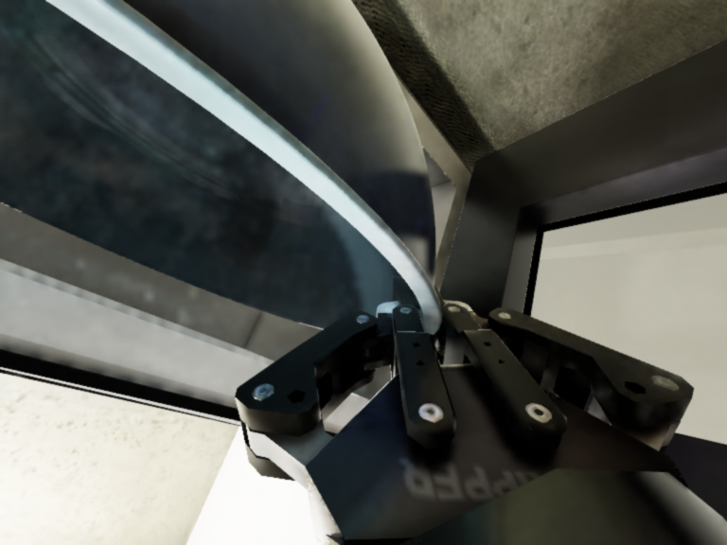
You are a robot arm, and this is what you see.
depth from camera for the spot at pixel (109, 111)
Around 0.217 metres.
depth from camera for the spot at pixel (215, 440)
Around 0.449 metres.
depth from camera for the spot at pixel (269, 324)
Around 0.421 metres.
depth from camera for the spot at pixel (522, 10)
Around 0.194 metres.
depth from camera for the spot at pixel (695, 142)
Around 0.146 metres.
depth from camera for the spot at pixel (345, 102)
Around 0.064 metres.
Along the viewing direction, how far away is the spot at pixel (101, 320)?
Around 0.115 metres.
